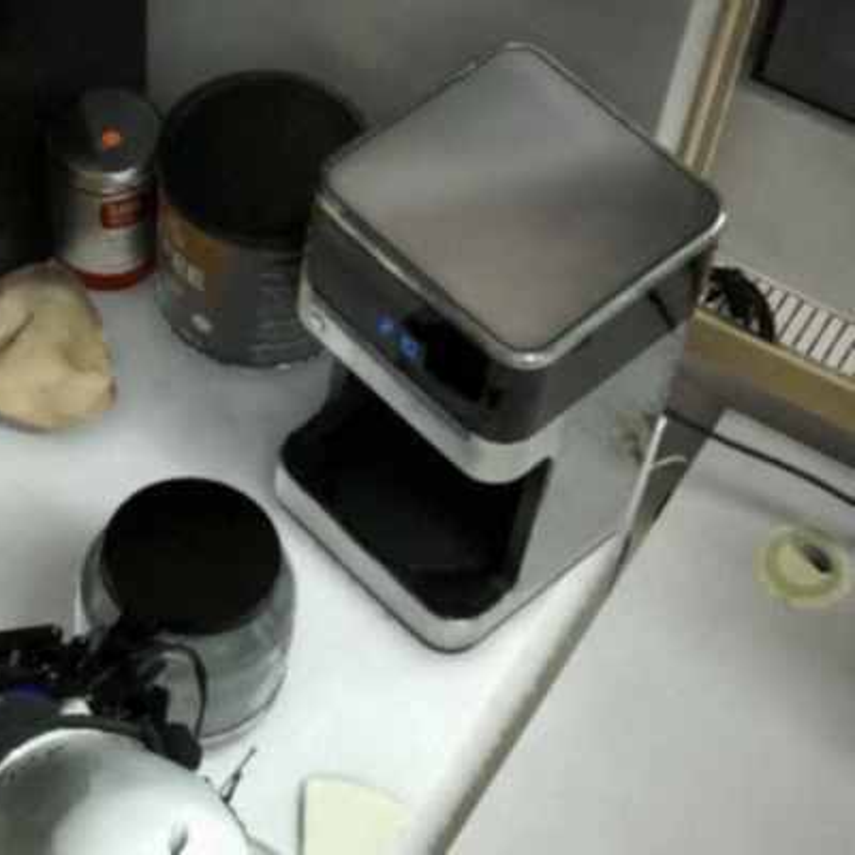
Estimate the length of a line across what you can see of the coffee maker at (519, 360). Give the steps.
Physical size ≈ 26.8 cm
Opposite edges: (301, 287), (662, 409)
Apparent size = √((662 − 301)² + (409 − 287)²) = 381 px
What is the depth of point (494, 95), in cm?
154.2
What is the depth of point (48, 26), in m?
1.757
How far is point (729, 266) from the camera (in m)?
1.913
